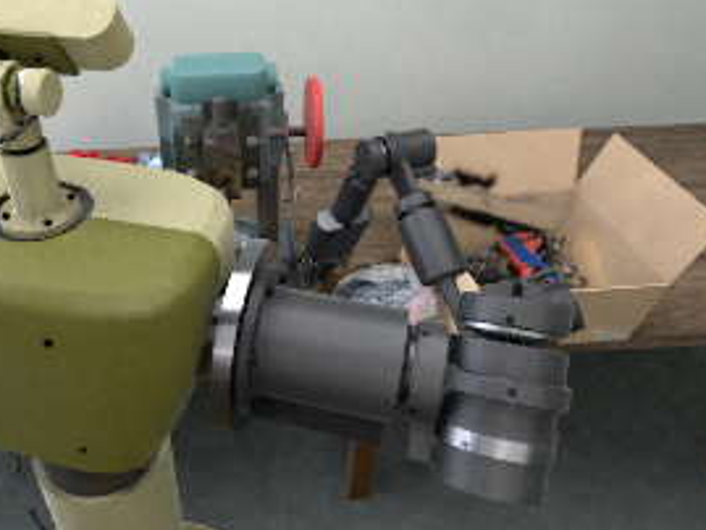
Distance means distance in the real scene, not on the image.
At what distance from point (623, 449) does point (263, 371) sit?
1.728 metres

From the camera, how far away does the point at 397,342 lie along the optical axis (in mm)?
502

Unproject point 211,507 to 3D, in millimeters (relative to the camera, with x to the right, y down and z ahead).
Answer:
(-386, 642, 1660)

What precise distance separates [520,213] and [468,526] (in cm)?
84.3

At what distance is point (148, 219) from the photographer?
498mm

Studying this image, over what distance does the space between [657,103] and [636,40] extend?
8.92 inches

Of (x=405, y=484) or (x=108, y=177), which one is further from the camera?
(x=405, y=484)

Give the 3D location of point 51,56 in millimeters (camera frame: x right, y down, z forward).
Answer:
(-225, -155, 438)

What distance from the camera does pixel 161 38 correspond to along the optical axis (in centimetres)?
158.1

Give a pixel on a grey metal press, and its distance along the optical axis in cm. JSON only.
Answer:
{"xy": [221, 179], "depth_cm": 106.5}

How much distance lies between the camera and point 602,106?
6.509 feet

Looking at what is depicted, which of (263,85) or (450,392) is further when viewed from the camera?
(263,85)

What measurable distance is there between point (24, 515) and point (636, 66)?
204.9cm

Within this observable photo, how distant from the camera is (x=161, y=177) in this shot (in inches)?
21.68

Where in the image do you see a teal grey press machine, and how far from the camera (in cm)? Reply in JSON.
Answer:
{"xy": [190, 72], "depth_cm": 98.6}

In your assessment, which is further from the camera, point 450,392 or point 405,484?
point 405,484

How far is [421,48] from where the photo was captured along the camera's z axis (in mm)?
1755

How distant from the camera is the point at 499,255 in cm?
144.2

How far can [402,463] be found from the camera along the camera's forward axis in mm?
1846
